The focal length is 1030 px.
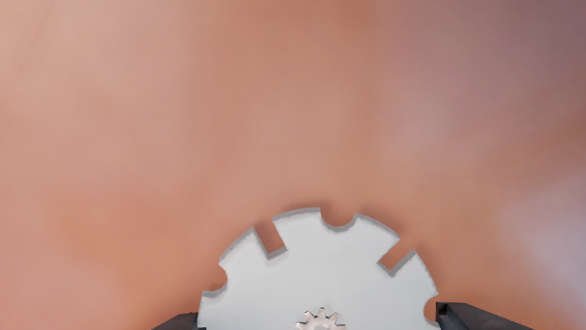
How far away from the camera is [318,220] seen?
116 mm

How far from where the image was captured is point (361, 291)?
11.8cm

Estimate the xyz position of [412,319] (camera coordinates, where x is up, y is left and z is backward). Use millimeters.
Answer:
(-18, -14, -118)

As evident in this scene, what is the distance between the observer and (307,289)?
11.7 cm

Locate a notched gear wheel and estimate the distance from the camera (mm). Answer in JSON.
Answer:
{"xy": [276, 320], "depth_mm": 118}

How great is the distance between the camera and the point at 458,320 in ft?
0.37

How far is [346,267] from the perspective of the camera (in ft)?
0.38

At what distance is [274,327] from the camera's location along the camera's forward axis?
11.8cm

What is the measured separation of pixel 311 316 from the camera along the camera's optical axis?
0.385 ft

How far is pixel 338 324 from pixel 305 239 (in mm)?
11

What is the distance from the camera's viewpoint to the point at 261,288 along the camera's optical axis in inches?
4.61

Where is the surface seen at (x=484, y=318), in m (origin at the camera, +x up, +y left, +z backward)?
(-0.017, -0.021, -0.113)
